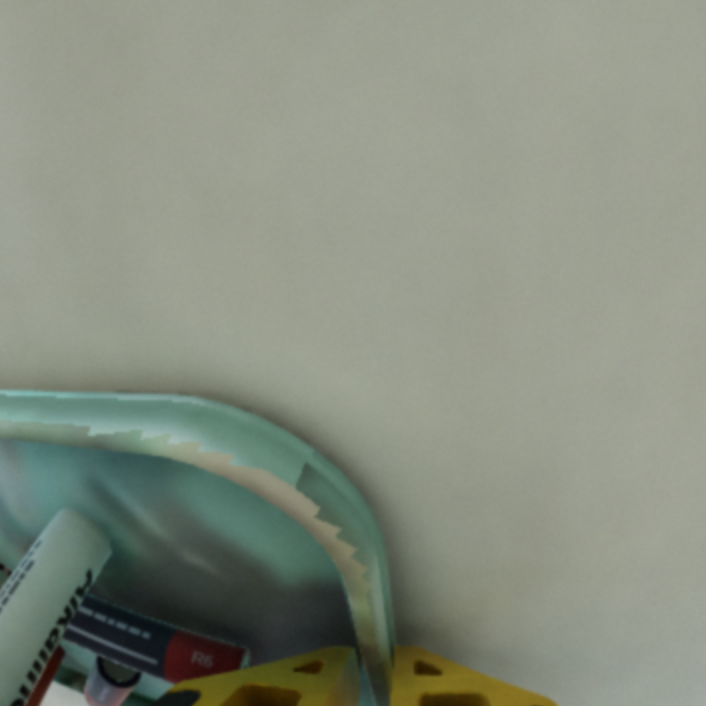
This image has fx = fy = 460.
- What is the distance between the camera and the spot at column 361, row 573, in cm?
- Roughly 6.0 cm
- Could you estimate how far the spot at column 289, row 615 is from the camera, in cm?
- Roughly 7.8 cm
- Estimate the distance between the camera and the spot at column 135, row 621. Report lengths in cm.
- Roughly 8.4 cm
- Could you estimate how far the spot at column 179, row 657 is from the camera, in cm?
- Roughly 7.8 cm
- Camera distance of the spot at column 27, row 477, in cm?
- Roughly 7.6 cm
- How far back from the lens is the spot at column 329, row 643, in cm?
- Roughly 8.1 cm
